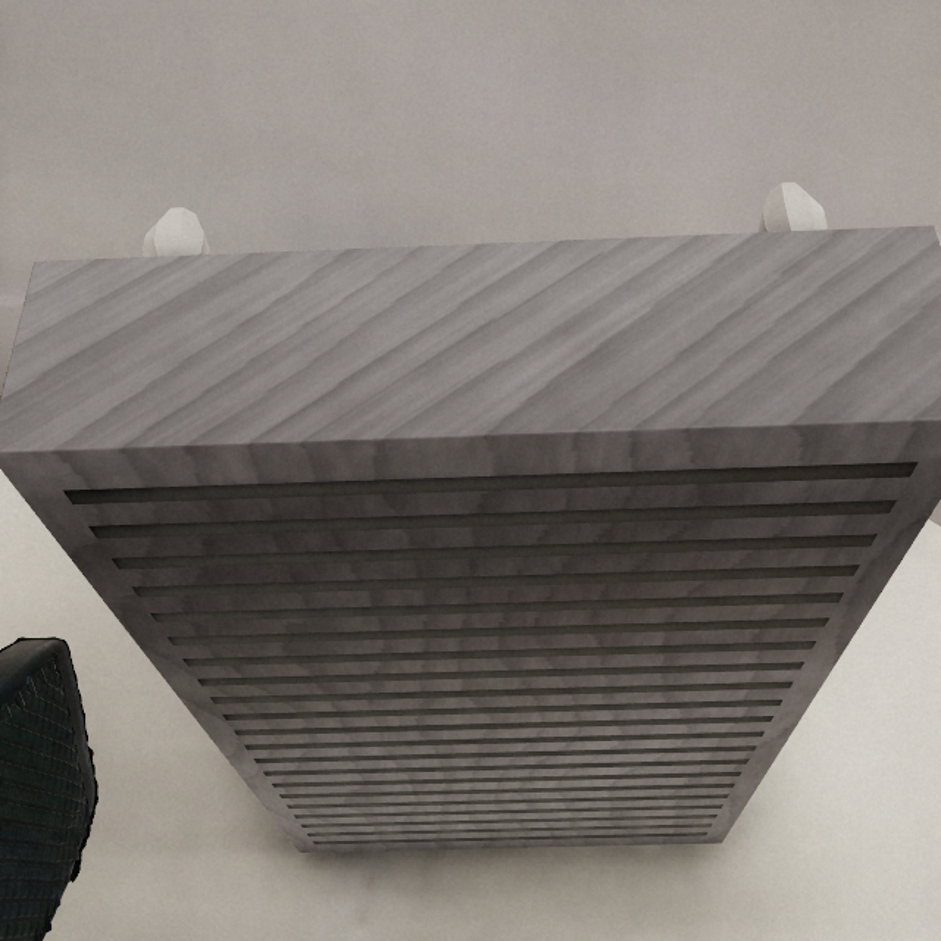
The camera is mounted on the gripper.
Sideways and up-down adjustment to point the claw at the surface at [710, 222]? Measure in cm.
right by 3.3 centimeters / up by 2.4 centimeters

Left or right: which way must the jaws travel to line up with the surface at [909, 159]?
right

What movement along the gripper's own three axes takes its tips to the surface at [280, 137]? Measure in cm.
left by 5.1 centimeters / up by 4.0 centimeters / forward by 12.6 centimeters

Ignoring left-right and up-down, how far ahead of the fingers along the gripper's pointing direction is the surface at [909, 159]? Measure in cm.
11.0 centimeters

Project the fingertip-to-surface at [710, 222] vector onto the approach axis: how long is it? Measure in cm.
12.5 centimeters

